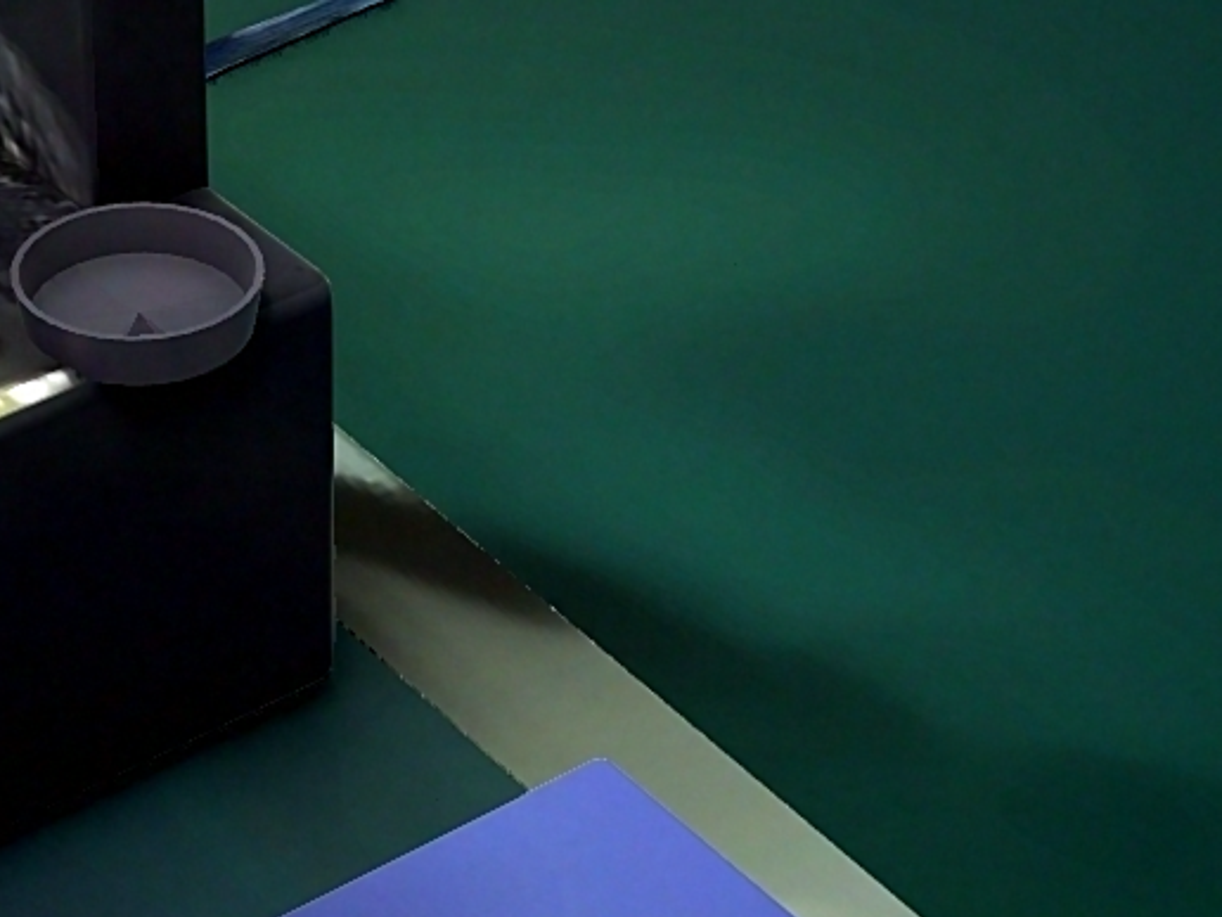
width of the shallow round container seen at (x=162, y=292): 46 mm
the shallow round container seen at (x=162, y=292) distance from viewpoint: 891 mm
